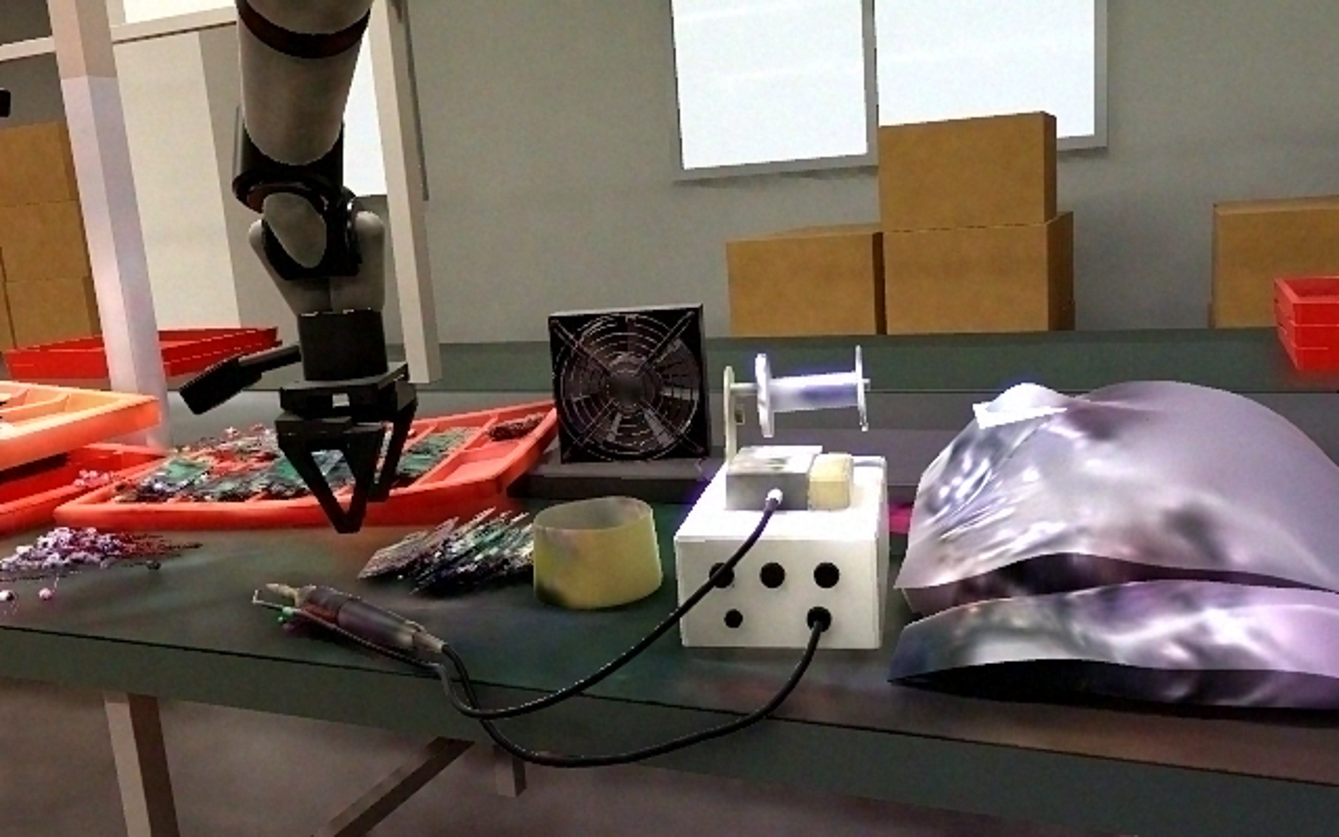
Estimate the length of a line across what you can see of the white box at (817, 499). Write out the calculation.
True span: about 10.6 cm
Opposite edges: (701, 499), (886, 499)
Span in the image = 886 - 701 = 185 px
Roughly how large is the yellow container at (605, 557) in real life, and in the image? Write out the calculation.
True span: about 7.7 cm
Opposite edges: (533, 560), (656, 546)
Span in the image = sqrt((656 - 533)^2 + (560 - 546)^2) = 124 px
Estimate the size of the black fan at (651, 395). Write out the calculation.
True span: about 13.3 cm
Opposite edges: (554, 402), (709, 392)
Span in the image = sqrt((709 - 554)^2 + (402 - 392)^2) = 155 px
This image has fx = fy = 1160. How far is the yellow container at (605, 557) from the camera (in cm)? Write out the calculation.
Distance = focal length * true span / span in the image = 1160 * 7.7 / 124 = 72.0 cm
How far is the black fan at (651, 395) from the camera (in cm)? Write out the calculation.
Distance = focal length * true span / span in the image = 1160 * 13.3 / 155 = 99.5 cm
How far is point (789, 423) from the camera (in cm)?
123.1
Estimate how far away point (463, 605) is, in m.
0.728
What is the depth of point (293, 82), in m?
0.584
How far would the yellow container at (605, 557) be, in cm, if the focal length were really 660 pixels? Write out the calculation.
Distance = focal length * true span / span in the image = 660 * 7.7 / 124 = 41.0 cm
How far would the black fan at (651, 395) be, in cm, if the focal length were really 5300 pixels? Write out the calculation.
Distance = focal length * true span / span in the image = 5300 * 13.3 / 155 = 454.8 cm
